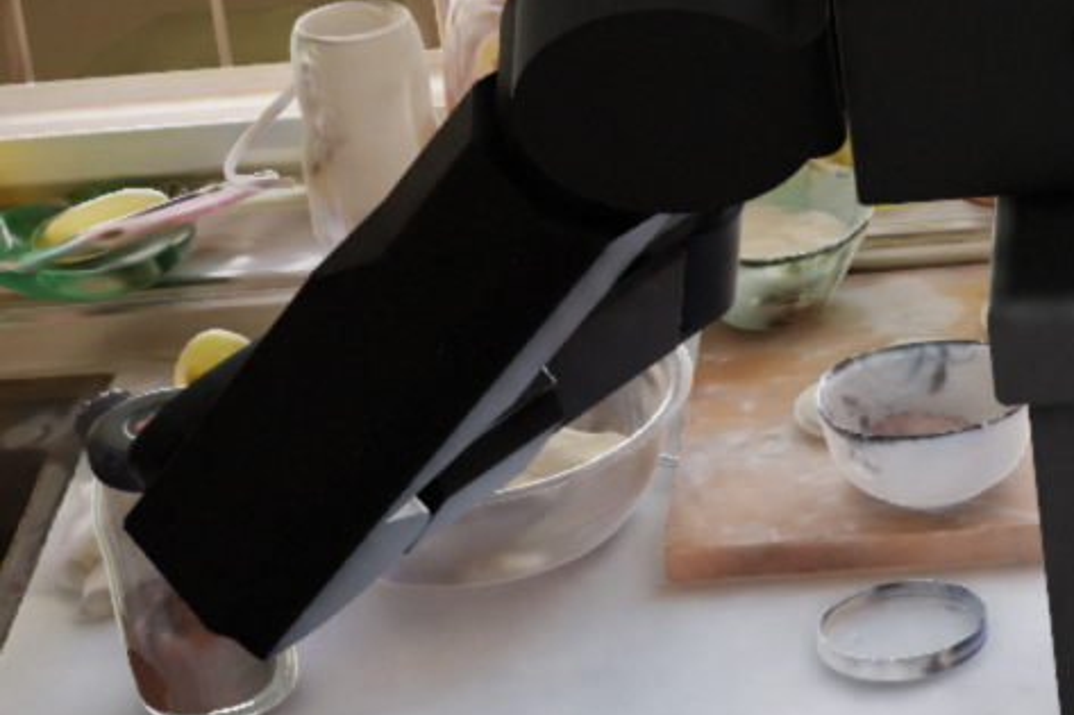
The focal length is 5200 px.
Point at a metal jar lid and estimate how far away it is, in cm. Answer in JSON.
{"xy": [913, 638], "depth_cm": 258.6}
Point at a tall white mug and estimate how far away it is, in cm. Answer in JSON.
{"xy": [382, 110], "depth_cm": 296.4}
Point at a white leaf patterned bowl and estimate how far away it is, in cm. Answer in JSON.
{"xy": [925, 473], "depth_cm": 263.4}
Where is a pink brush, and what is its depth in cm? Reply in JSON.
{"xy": [187, 212], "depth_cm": 300.5}
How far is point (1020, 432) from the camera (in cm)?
265.0
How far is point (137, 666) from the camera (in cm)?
258.7
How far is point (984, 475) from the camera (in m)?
2.65
